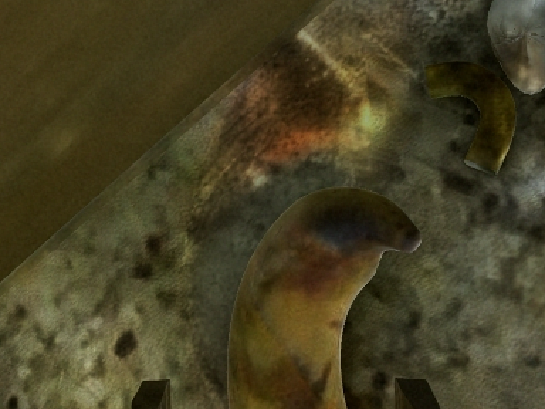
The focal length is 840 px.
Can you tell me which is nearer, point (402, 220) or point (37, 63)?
point (402, 220)

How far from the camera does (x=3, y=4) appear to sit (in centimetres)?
45.6

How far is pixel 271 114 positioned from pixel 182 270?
0.06 meters

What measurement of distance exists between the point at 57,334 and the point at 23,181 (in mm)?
143

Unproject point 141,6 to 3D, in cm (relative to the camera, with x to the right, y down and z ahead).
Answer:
(-6.6, -10.0, 42.7)

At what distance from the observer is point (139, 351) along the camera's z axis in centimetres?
28.9

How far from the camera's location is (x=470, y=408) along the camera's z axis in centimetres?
25.0

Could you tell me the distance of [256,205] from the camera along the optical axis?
0.948ft

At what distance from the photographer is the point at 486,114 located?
0.870 ft

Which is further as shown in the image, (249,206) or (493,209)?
(249,206)

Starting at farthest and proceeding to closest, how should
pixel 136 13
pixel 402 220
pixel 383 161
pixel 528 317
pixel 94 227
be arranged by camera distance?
pixel 136 13
pixel 94 227
pixel 383 161
pixel 528 317
pixel 402 220

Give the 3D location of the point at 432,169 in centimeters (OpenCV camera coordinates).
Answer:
(5.2, -1.1, 27.2)

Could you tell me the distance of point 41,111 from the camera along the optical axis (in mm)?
430

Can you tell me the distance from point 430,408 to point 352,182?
12.0cm

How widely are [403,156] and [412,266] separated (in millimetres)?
37

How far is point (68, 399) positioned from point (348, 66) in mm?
152

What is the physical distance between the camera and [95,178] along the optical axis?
0.41 meters

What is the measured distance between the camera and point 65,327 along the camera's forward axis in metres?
0.30

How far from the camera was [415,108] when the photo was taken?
28.0 cm

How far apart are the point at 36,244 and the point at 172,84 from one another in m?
0.10

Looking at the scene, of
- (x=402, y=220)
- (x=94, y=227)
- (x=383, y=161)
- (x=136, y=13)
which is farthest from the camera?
(x=136, y=13)

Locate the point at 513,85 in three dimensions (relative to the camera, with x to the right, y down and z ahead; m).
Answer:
(0.077, -0.038, 0.271)

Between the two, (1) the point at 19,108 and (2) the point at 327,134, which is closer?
(2) the point at 327,134
